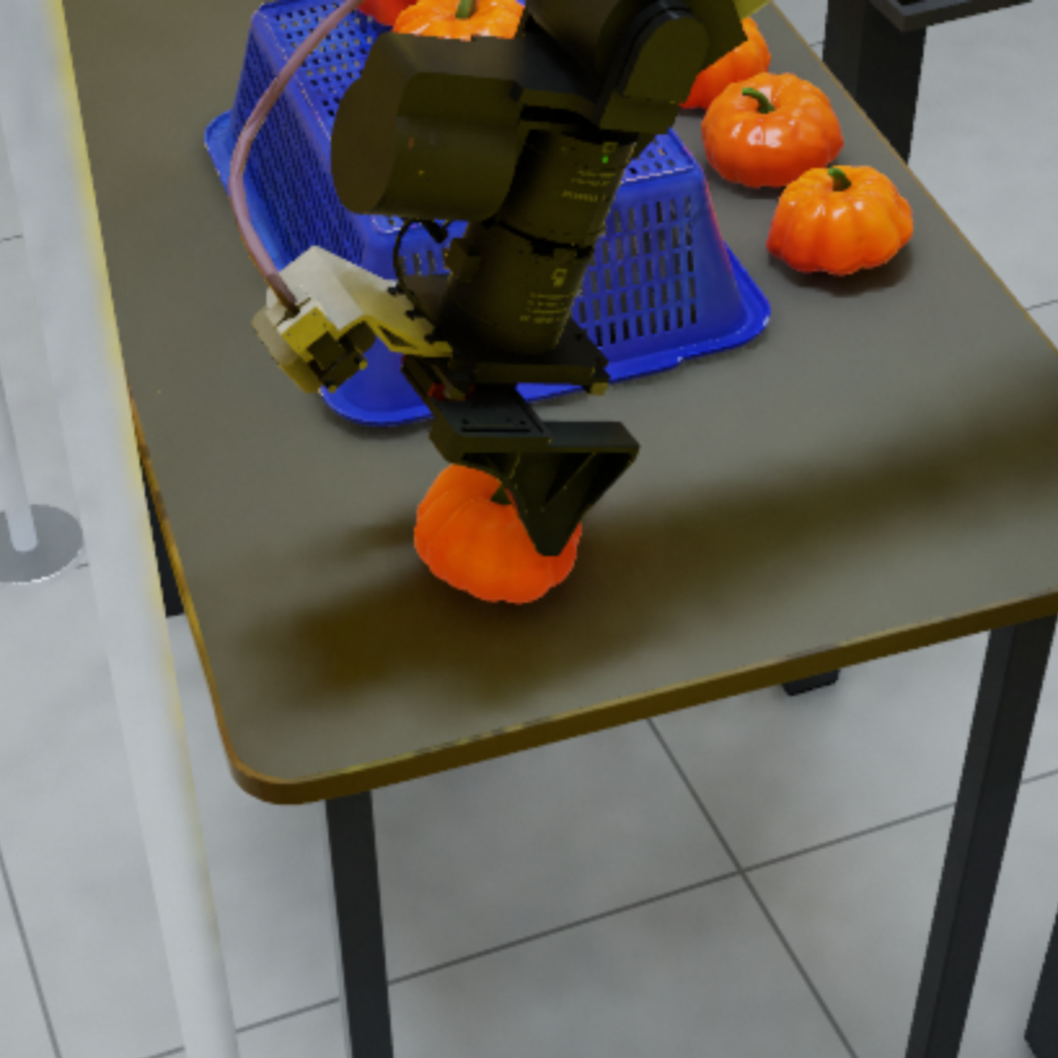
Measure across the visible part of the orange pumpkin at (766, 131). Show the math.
Real span ≈ 7.7 cm
Edges: (706, 150), (832, 112)
Apparent span = √((832 - 706)² + (150 - 112)²) = 132 px
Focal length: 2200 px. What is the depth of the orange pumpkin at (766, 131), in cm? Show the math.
Distance from the camera = focal length · real span / apparent span = 2200 · 7.7 / 132 = 128.3 cm
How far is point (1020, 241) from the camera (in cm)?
252.1
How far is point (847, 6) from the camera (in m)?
1.569
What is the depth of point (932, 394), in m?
1.187
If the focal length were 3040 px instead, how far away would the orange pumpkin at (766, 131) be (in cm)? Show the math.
Distance from the camera = focal length · real span / apparent span = 3040 · 7.7 / 132 = 177.3 cm
